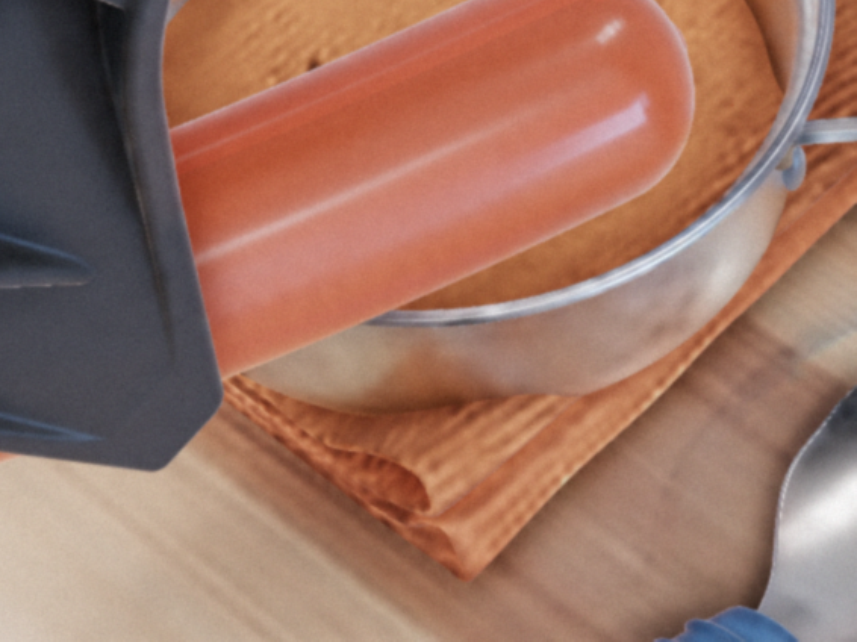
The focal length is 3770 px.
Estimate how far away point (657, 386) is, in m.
0.456
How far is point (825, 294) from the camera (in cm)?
46.7
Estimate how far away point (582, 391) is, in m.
0.447
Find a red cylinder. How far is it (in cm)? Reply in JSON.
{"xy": [567, 121], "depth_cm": 38.9}
